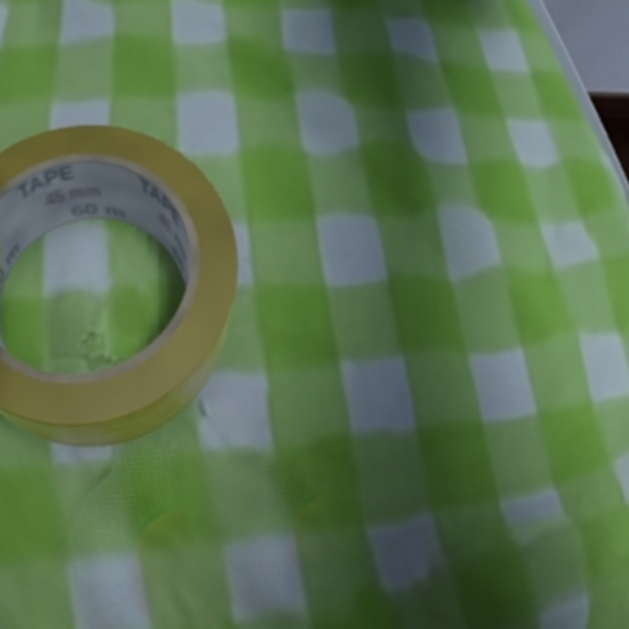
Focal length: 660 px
closer to camera (point column 157, row 223 vs point column 152, row 367)	point column 152, row 367
measured depth of the yellow tape roll seen at column 197, row 242 (mm)	219
camera range to point column 61, row 433 (mm)	202
point column 83, row 168 distance to camera (mm)	225
depth reading for point column 3, row 235 (mm)	226
point column 16, row 147 depth from viewpoint (mm)	217
viewer distance to point column 197, row 306 (mm)	211
